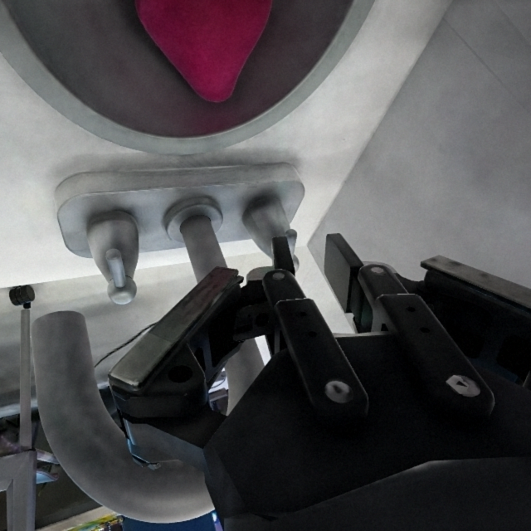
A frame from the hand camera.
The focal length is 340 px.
Distance from the fingertips to the faucet handle at (114, 244): 0.100 meters.
Relative to where the gripper currently aims, the spot at pixel (215, 111) lies 0.047 meters left and 0.060 meters up.
Measured against the spot at pixel (241, 207) and the spot at pixel (442, 17), the gripper tips sit closer to the spot at pixel (241, 207).
In the gripper's forward direction, the gap from the tips to the spot at pixel (215, 111) measures 0.059 meters.
